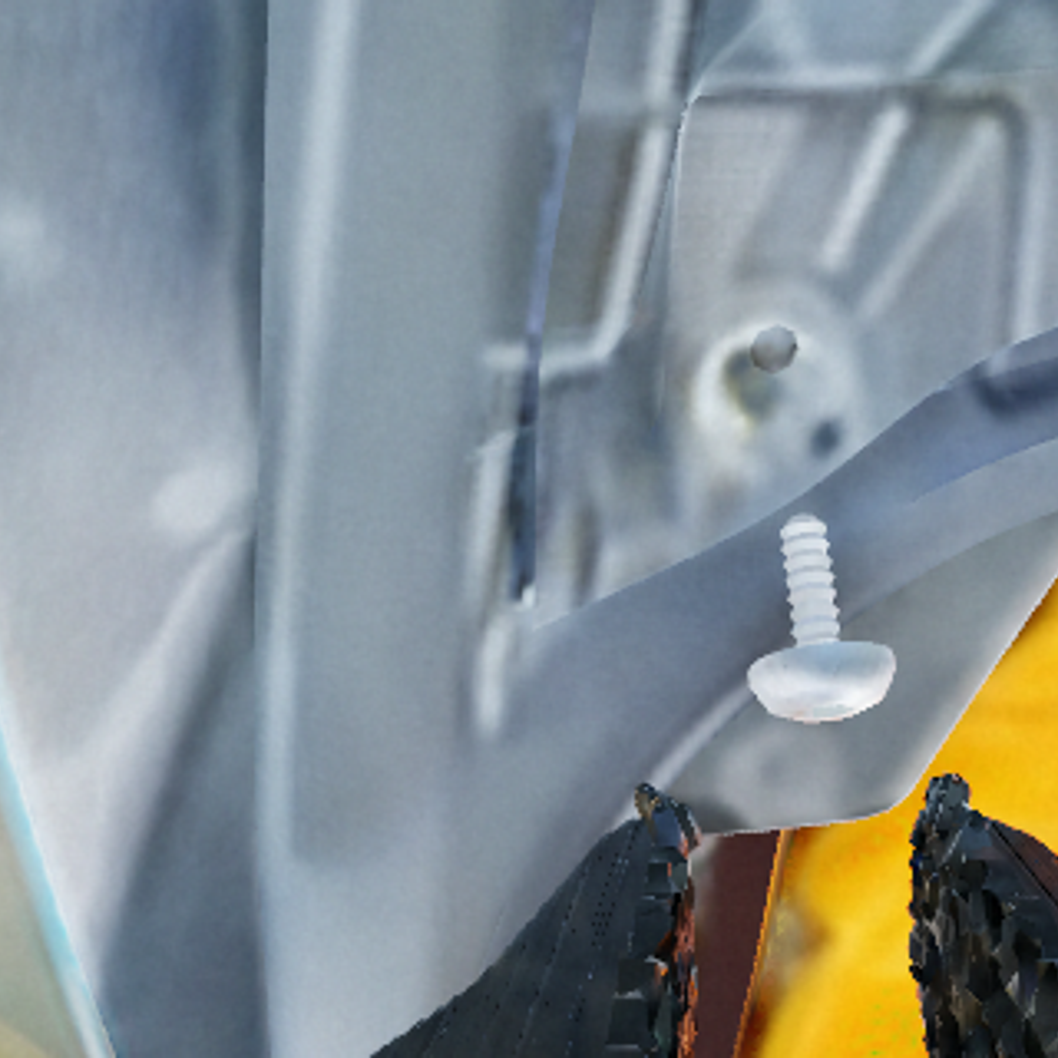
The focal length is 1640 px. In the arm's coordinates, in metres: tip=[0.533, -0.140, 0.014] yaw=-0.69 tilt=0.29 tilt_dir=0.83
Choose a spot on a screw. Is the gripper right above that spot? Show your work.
Screw: pixel (844, 686)
Going straight down, the gripper lands at: (764, 669)
Offset right in the picture: about 0.004 m
Offset up in the picture: about 0.011 m
Picture right, in the arm's axes = (cos(yaw), sin(yaw)) = (cos(-0.69), sin(-0.69)) = (0.771, -0.637)
Picture up, in the arm's axes = (-sin(yaw), cos(yaw)) = (0.637, 0.771)
Move = offset right * picture right + offset up * picture up = 0.004 * (0.771, -0.637) + 0.011 * (0.637, 0.771) = (0.010, 0.006) m
New position = tip + move = (0.533, -0.140) + (0.010, 0.006) = (0.543, -0.134) m
Length of the move = sqrt(0.010^2 + 0.006^2) = 0.012 m
Lined up (within 0.02 m)? 0.012 < 0.02, so yes
